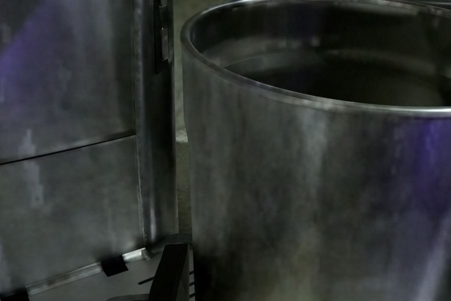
> Gripper-to-surface at (153, 82) alignment offset, please. In m, please.
left: 0.07 m / up: 0.04 m
> How much space is there between your fingertips and the surface at (127, 270) in m?
0.16 m
> The surface at (21, 41) — how much sideways and how much up or down to line up in m?
left: 0.12 m / up: 0.07 m
> Please estimate how far the surface at (153, 82) lies ahead of the gripper tips along its pointing axis. In m, please.
0.11 m
